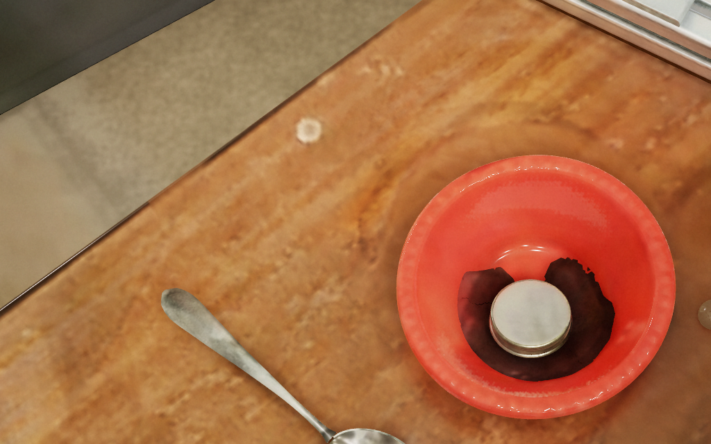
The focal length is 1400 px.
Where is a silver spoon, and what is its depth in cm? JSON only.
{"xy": [185, 316], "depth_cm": 79.5}
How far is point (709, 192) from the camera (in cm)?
79.6
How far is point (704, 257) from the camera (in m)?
0.783
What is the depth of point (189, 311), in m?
0.796
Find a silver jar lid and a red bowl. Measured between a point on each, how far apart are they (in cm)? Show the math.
Silver jar lid: at (534, 303), depth ≈ 76.2 cm
Red bowl: at (494, 210), depth ≈ 77.3 cm
Offset across the image ≈ 5.5 cm
Depth offset = 77.3 - 76.2 = 1.1 cm
Straight-line distance = √(offset across the image² + depth offset²) = √(5.5² + 1.1²) = 5.6 cm
